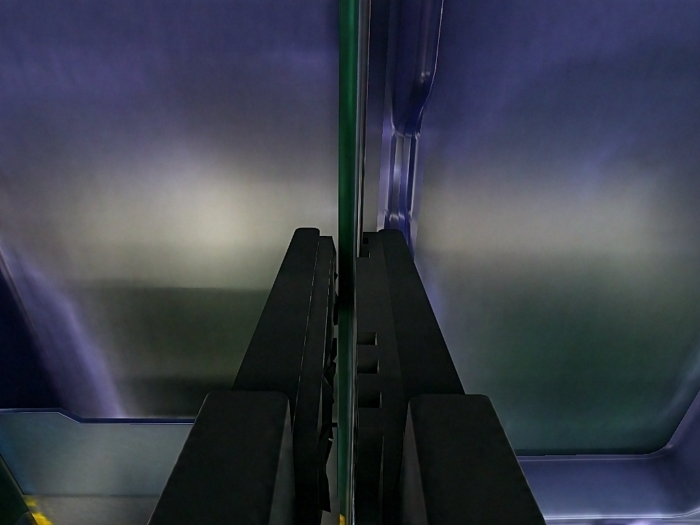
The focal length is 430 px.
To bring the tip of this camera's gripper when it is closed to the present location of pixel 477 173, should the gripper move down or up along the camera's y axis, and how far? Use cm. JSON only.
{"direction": "up", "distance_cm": 2.0}

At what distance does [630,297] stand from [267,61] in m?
0.099

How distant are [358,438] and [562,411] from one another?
0.114 metres

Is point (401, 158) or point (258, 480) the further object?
point (401, 158)

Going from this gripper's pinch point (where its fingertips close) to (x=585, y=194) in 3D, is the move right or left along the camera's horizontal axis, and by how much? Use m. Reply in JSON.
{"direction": "right", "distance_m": 0.051}

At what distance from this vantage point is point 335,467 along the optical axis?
9.3cm

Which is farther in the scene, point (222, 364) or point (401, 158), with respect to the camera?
point (222, 364)

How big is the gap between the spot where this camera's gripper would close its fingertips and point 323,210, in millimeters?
28

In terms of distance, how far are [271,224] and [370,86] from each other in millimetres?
36

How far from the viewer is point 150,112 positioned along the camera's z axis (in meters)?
0.084

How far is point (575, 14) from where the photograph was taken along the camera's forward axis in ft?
0.250

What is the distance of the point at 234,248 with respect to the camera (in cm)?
9.9

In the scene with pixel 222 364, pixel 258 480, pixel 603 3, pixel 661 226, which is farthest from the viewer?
pixel 222 364

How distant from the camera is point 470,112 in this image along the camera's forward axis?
0.277 ft

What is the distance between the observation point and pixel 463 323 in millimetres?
111

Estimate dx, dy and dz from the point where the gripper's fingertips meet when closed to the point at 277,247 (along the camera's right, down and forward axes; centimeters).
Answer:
(-1.6, -0.5, 2.9)

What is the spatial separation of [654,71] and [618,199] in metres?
0.025

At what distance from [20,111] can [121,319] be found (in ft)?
0.167

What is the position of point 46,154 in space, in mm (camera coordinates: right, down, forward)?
(-62, -22, 88)

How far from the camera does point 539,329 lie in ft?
0.366

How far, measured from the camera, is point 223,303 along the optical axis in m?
0.107

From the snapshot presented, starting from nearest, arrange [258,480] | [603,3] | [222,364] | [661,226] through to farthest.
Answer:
[258,480] < [603,3] < [661,226] < [222,364]

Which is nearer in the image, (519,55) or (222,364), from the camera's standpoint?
(519,55)

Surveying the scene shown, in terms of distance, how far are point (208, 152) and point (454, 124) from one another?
5.0 cm

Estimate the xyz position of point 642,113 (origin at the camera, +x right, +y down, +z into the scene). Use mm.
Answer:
(57, -29, 85)

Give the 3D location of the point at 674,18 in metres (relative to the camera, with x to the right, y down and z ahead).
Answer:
(0.057, -0.043, 0.077)

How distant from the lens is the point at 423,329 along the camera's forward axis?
0.046 m
